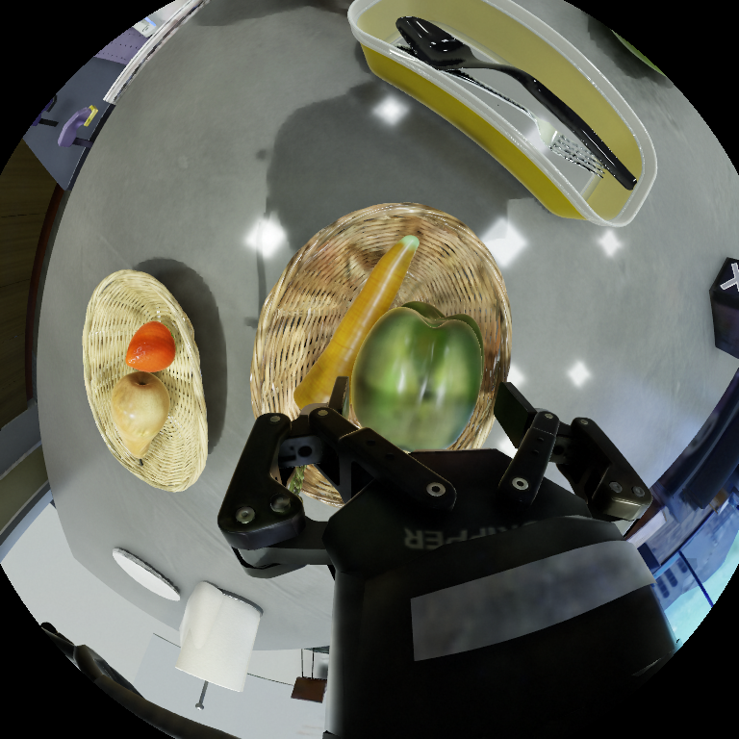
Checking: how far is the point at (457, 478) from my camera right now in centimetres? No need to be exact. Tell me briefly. It's 8 centimetres away.
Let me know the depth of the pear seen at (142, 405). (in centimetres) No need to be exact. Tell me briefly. I'd estimate 20 centimetres.
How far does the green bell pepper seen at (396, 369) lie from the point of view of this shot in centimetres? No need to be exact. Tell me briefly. The camera is 14 centimetres from the green bell pepper seen at (396, 369).
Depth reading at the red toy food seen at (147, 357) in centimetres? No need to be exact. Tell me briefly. It's roughly 19 centimetres from the lens.
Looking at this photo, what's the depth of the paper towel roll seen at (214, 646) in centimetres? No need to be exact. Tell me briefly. Somewhere near 31 centimetres.
